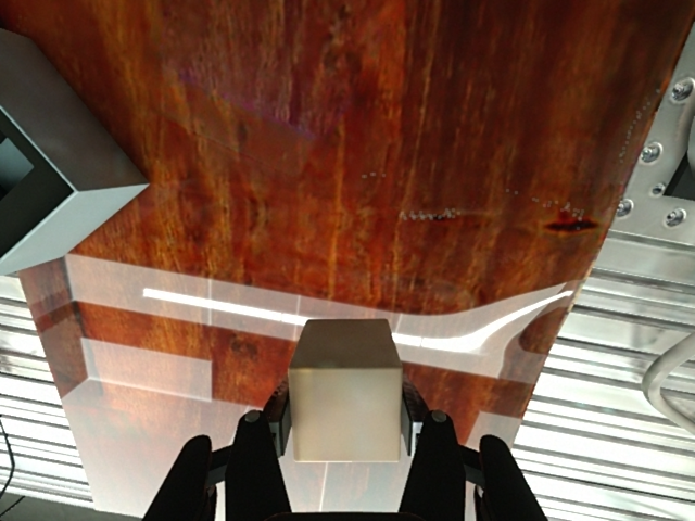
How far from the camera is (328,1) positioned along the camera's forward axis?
8.74 inches

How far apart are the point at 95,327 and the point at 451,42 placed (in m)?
0.479

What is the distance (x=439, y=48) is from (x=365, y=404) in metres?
0.264

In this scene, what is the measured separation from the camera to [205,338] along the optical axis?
0.339m

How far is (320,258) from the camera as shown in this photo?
294 mm

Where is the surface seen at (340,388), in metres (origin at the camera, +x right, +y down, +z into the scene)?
(-0.003, 0.063, 0.140)

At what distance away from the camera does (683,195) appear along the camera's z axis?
23.0cm

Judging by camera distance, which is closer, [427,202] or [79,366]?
[427,202]

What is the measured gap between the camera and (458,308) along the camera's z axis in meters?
0.301

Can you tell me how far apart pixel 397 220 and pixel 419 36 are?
0.148 m

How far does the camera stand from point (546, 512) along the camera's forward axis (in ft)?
1.309

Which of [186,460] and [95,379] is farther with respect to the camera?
[95,379]

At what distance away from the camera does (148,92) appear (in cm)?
25.3

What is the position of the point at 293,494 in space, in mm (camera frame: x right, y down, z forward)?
(-80, 348, 423)

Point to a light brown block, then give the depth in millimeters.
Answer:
(362, 391), 140 millimeters

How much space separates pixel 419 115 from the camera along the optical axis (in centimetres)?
24.4

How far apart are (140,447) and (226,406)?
0.167 metres

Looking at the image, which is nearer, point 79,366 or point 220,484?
point 79,366
